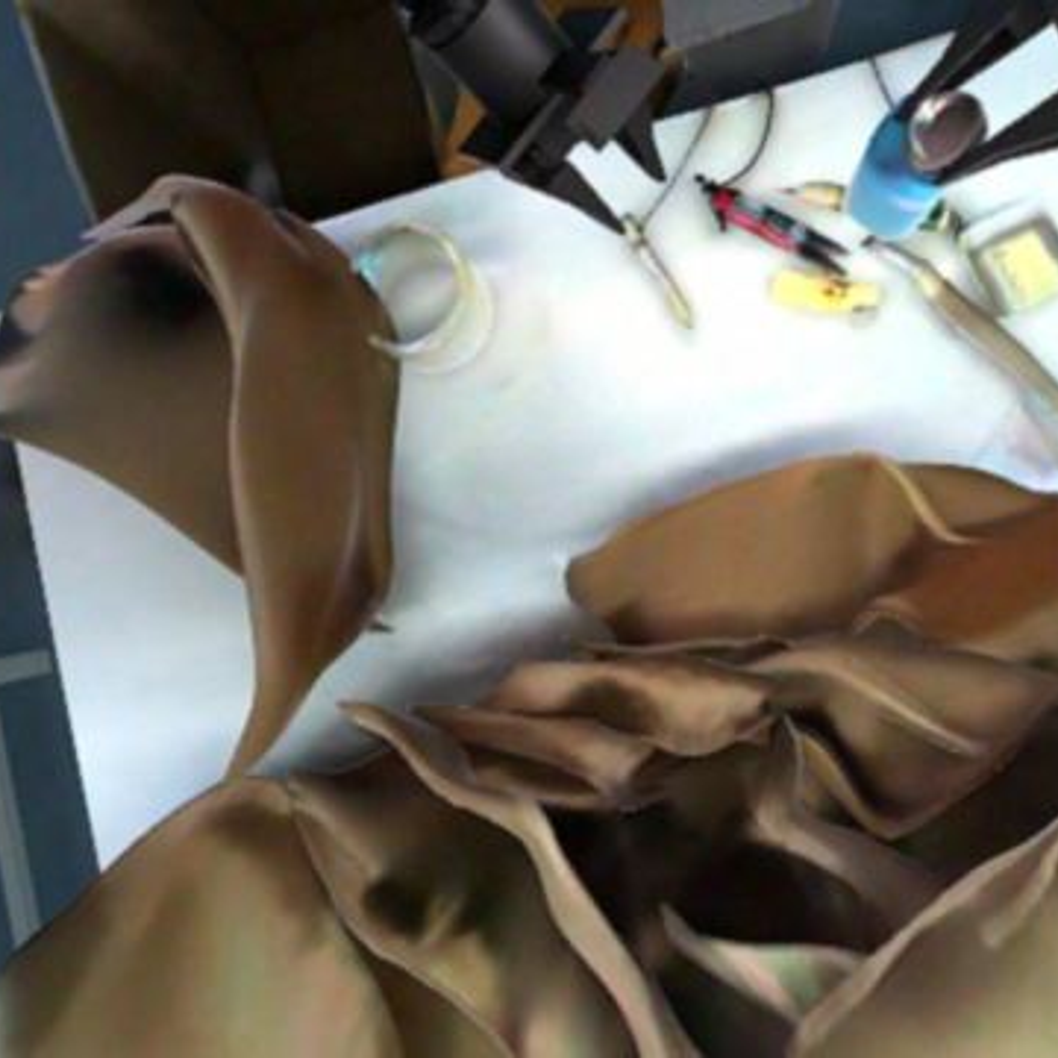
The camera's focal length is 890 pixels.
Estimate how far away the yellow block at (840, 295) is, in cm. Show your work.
True span ≈ 7.4 cm
Opposite edges: (773, 286), (878, 301)
Apparent span = √((878 − 773)² + (301 − 286)²) = 106 px
Distance = focal length × true span ÷ apparent span = 890 × 7.4 ÷ 106 = 62.1 cm
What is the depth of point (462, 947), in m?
0.52
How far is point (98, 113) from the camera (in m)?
1.01
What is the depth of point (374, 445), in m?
0.64
